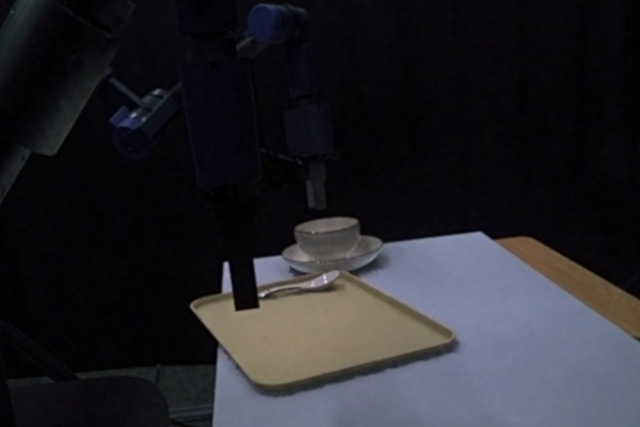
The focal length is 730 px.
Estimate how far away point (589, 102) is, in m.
2.200
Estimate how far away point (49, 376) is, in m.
2.074
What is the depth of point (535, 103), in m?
2.211
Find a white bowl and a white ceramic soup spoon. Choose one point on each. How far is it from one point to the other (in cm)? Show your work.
White bowl: at (317, 241), depth ≈ 123.4 cm
White ceramic soup spoon: at (329, 280), depth ≈ 117.4 cm
Offset across the image ≈ 6.8 cm
Depth offset = 123.4 - 117.4 = 6.0 cm
Distance = √(offset across the image² + depth offset²) = √(6.8² + 6.0²) = 9.1 cm
